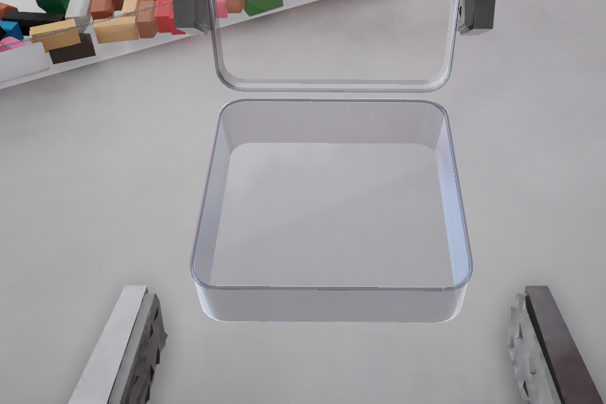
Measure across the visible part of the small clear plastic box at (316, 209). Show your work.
Physical size ≈ 5.7 cm
Endpoints: (199, 209), (464, 211)
Size in the image = sqrt((464 - 199)^2 + (211 - 209)^2) = 265 px
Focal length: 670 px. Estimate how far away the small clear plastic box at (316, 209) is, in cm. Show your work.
Depth = focal length * physical size / size in the image = 670 * 5.7 / 265 = 14.4 cm
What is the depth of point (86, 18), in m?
0.238
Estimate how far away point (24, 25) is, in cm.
23.3
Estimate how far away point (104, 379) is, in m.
0.115
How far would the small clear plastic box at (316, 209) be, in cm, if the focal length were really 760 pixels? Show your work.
Depth = focal length * physical size / size in the image = 760 * 5.7 / 265 = 16.3 cm
